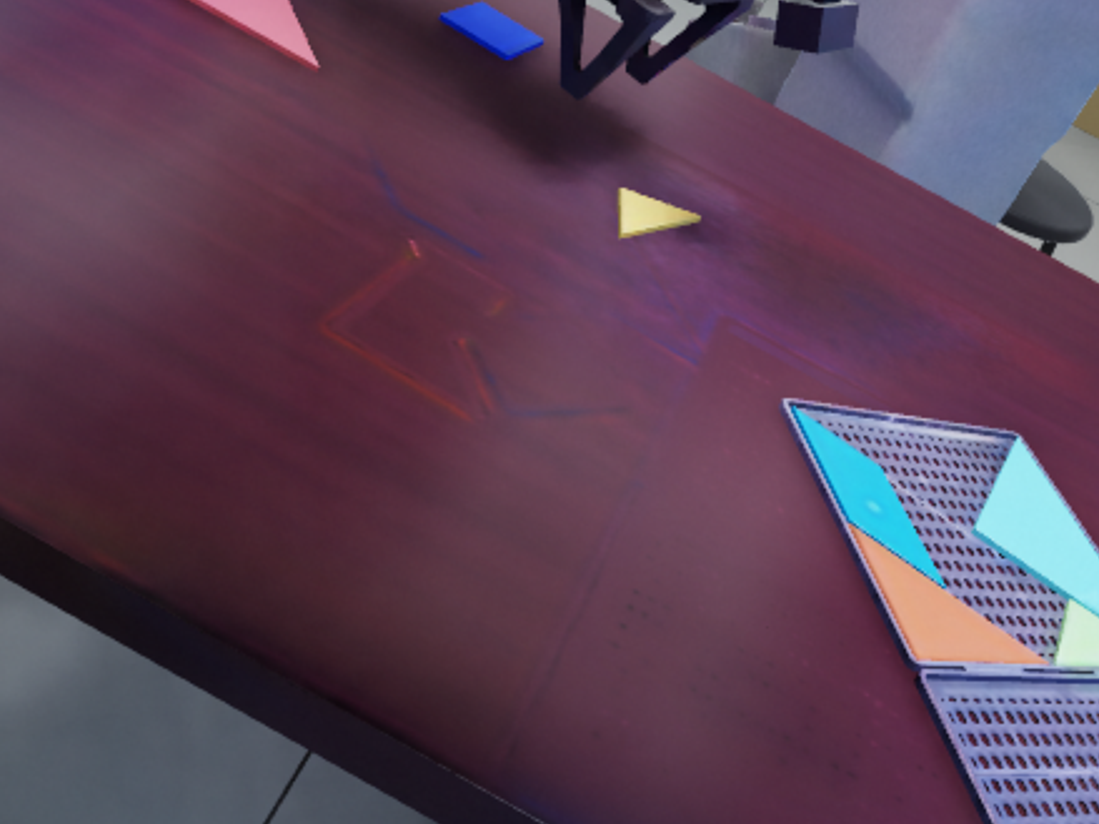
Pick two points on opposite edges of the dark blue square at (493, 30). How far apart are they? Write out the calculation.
True span ≈ 5.1 cm
Endpoints: (458, 9), (527, 51)
Span in pixels = sqrt((527 - 458)^2 + (51 - 9)^2) = 81 px
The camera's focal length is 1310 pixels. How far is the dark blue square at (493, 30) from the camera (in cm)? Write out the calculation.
Depth = focal length * true span / span in pixels = 1310 * 5.1 / 81 = 82.5 cm
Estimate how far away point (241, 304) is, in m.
0.500
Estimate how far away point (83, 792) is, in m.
1.074
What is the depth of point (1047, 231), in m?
1.771
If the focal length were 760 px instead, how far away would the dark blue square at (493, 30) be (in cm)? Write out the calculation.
Depth = focal length * true span / span in pixels = 760 * 5.1 / 81 = 47.9 cm
